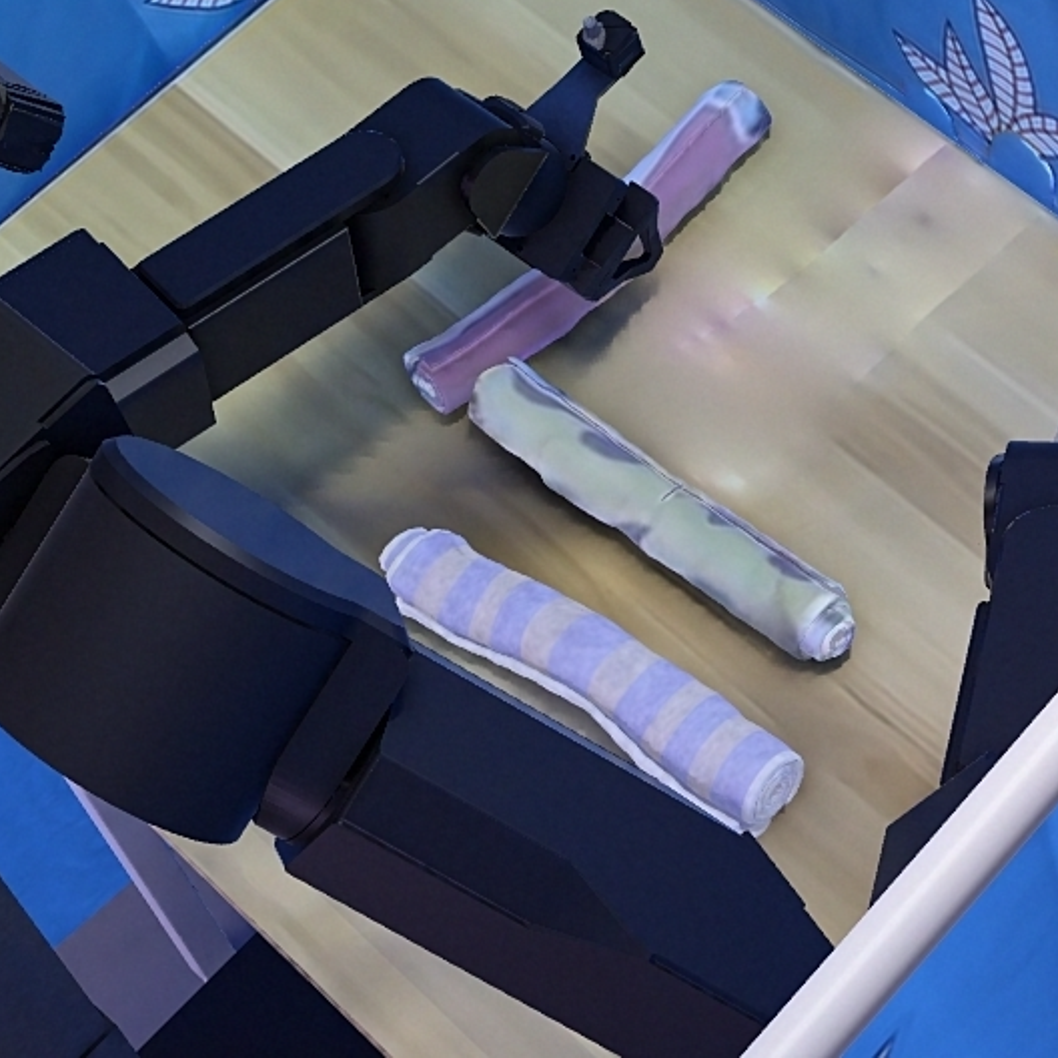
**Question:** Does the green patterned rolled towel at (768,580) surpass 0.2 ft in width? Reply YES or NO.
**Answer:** NO

